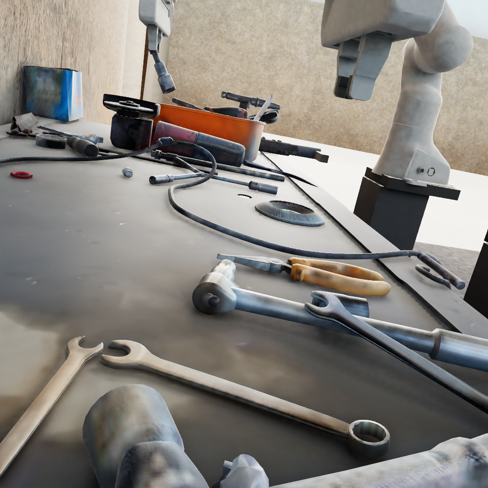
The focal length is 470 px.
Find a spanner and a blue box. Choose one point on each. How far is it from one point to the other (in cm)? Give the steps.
Spanner: pixel (299, 413), depth ≈ 24.5 cm
Blue box: pixel (54, 86), depth ≈ 118.5 cm
Gap across the image ≈ 69.6 cm
Depth gap = 118.5 - 24.5 = 94.0 cm
Straight-line distance = √(gap across the image² + depth gap²) = √(69.6² + 94.0²) = 117.0 cm
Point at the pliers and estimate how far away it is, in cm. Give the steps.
Position in the image: (350, 274)
Edge pixels: (245, 255), (391, 288)
Apparent size = √((391 - 245)² + (288 - 255)²) = 150 px
Real size ≈ 14.3 cm
Depth = focal length · real size / apparent size = 470 · 14.3 / 150 = 44.8 cm
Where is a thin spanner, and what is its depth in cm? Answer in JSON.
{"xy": [74, 364], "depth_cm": 25.4}
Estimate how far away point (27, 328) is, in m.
0.28
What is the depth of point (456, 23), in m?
1.10
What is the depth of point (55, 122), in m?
1.19
